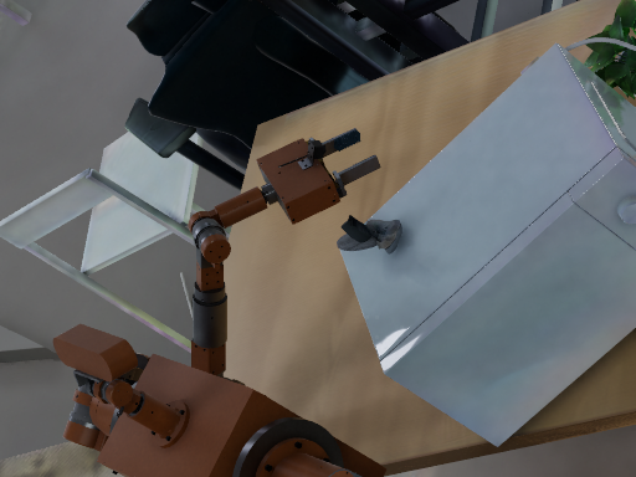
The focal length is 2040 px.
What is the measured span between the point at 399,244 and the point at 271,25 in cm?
116.5

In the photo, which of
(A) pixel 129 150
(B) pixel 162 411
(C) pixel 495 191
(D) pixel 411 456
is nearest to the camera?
(B) pixel 162 411

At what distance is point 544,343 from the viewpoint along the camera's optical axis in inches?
115.01

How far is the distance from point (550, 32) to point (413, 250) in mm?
650

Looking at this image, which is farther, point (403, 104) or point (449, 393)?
point (403, 104)

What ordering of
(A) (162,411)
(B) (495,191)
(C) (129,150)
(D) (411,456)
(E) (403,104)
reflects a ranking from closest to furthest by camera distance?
1. (A) (162,411)
2. (B) (495,191)
3. (D) (411,456)
4. (E) (403,104)
5. (C) (129,150)

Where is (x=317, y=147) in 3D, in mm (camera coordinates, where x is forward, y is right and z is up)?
(3319, -1, 148)

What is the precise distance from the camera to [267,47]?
4.112 m

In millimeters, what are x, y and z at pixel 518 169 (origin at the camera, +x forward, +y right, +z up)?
(2899, 285, 98)

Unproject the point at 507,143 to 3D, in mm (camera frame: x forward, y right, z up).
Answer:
(2947, 273, 137)

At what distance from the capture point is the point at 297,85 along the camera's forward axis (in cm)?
427.7

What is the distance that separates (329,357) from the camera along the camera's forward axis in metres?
3.467

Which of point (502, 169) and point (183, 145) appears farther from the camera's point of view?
point (183, 145)

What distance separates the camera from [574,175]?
280.2cm

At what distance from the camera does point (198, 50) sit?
394.4cm

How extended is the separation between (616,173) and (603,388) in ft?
1.183

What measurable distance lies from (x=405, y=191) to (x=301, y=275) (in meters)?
0.613

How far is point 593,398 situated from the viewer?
2960 millimetres

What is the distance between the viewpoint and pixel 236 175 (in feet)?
14.969

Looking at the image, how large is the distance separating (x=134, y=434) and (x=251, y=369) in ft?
2.657

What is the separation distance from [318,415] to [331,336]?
15.5cm

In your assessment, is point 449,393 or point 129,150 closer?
point 449,393

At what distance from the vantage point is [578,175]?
2.797 m
